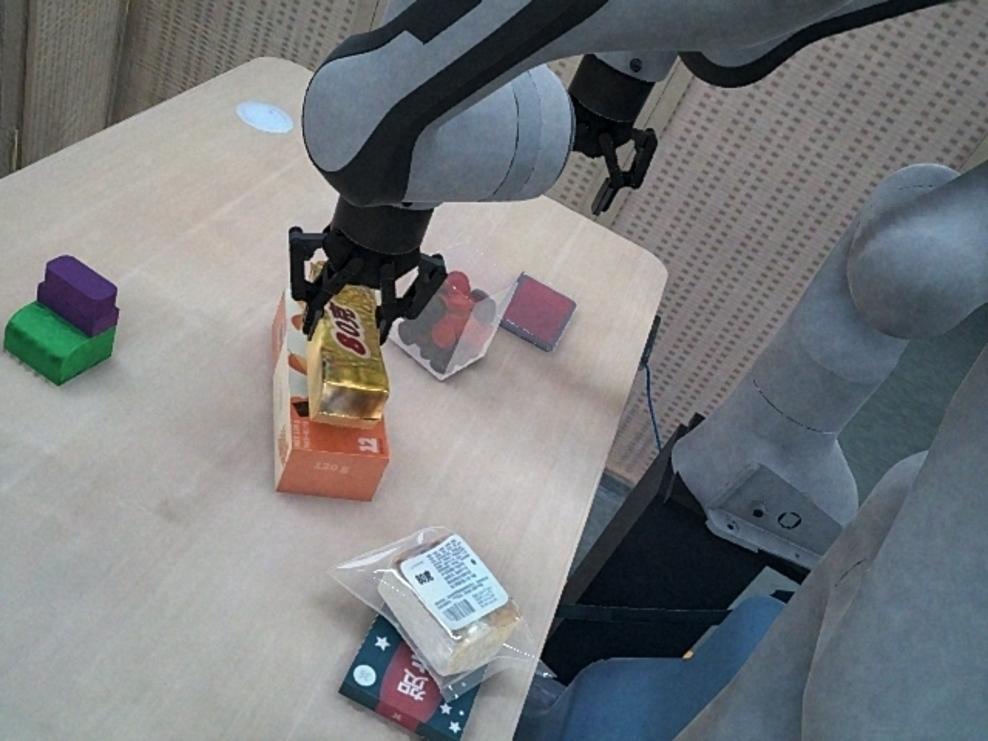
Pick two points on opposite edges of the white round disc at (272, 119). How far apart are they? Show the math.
Real size ≈ 7.8 cm
Opposite edges: (236, 107), (293, 126)
Size in pixels = √((293 − 236)² + (126 − 107)²) = 60 px
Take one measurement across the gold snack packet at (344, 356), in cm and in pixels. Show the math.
Real size ≈ 6.8 cm
Opposite edges: (307, 359), (382, 355)
Size in pixels = √((382 − 307)² + (359 − 355)²) = 75 px
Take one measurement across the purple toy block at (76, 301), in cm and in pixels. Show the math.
Real size ≈ 4.9 cm
Opposite edges: (64, 319), (97, 272)
Size in pixels = √((97 − 64)² + (319 − 272)²) = 57 px
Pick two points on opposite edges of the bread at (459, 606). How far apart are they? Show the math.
Real size ≈ 8.2 cm
Opposite edges: (413, 649), (492, 576)
Size in pixels = √((492 − 413)² + (649 − 576)²) = 108 px
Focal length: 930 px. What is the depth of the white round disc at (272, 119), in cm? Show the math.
Distance from the camera = focal length × real size ÷ size in pixels = 930 × 7.8 ÷ 60 = 120.9 cm
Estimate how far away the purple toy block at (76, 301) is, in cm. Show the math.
Distance from the camera = focal length × real size ÷ size in pixels = 930 × 4.9 ÷ 57 = 79.9 cm
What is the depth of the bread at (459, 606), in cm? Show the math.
Distance from the camera = focal length × real size ÷ size in pixels = 930 × 8.2 ÷ 108 = 70.6 cm
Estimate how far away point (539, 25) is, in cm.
44.1
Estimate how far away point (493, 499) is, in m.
0.890
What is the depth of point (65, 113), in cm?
169.8
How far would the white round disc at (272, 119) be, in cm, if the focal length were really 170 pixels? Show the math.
Distance from the camera = focal length × real size ÷ size in pixels = 170 × 7.8 ÷ 60 = 22.1 cm
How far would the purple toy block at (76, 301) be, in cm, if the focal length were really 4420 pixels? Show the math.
Distance from the camera = focal length × real size ÷ size in pixels = 4420 × 4.9 ÷ 57 = 380.0 cm
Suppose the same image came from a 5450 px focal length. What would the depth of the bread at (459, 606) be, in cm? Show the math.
Distance from the camera = focal length × real size ÷ size in pixels = 5450 × 8.2 ÷ 108 = 413.8 cm
